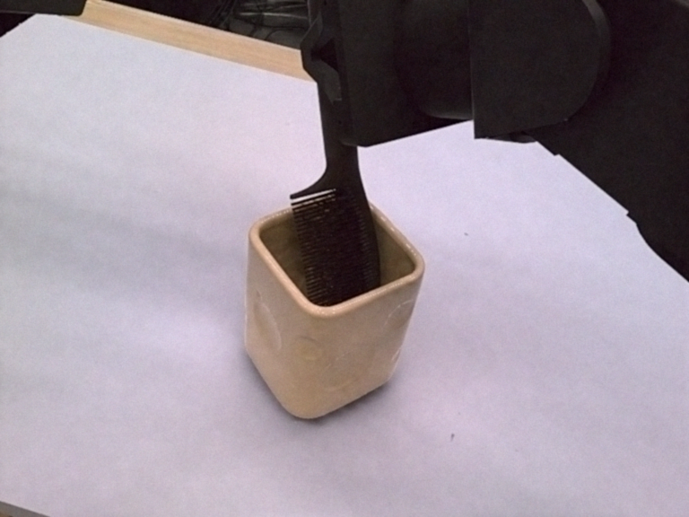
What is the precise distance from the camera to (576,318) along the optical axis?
0.499 metres

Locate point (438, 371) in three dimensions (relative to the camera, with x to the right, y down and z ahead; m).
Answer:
(0.065, 0.078, 0.446)

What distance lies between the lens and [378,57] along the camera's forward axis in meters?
0.249

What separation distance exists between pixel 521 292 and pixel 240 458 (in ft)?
0.848

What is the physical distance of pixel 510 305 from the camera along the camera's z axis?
499 millimetres

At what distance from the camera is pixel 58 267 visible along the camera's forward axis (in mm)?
465

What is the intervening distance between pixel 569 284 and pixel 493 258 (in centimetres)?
6.4

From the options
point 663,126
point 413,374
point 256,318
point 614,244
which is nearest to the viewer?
point 663,126

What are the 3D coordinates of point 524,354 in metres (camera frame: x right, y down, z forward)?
(0.131, 0.070, 0.466)

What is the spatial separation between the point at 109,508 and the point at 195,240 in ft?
0.706

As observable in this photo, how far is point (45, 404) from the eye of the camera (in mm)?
388

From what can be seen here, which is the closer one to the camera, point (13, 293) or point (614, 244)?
point (13, 293)

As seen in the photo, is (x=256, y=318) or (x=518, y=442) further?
(x=518, y=442)

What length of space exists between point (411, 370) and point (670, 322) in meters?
0.225

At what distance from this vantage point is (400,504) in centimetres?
37.4

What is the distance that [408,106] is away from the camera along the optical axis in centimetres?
26.2

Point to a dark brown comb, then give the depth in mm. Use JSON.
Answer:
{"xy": [358, 225], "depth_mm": 377}

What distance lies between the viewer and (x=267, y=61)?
0.757m
